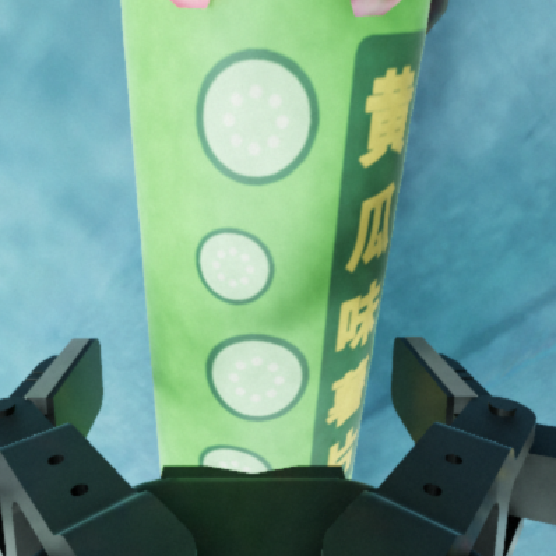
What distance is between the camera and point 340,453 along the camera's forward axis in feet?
0.469

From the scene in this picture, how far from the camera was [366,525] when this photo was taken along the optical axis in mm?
65

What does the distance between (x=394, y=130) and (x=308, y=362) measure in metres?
0.053

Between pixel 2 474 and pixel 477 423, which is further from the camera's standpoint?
pixel 477 423

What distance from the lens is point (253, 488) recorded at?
0.272 ft

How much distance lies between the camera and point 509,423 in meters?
0.103

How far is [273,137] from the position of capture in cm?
8.8

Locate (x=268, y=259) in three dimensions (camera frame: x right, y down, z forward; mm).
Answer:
(-2, -4, 101)

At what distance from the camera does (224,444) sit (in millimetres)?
129

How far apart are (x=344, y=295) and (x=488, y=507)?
47 millimetres

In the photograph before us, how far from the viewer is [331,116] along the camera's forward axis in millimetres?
88

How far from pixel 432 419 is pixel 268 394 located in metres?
0.038

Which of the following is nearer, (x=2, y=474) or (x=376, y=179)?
(x=2, y=474)

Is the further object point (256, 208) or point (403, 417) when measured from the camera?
point (403, 417)

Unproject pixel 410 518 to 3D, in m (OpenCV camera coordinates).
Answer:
(0.016, 0.029, 0.066)

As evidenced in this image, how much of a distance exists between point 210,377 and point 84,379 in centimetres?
3.6

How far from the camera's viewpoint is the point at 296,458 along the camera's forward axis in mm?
132
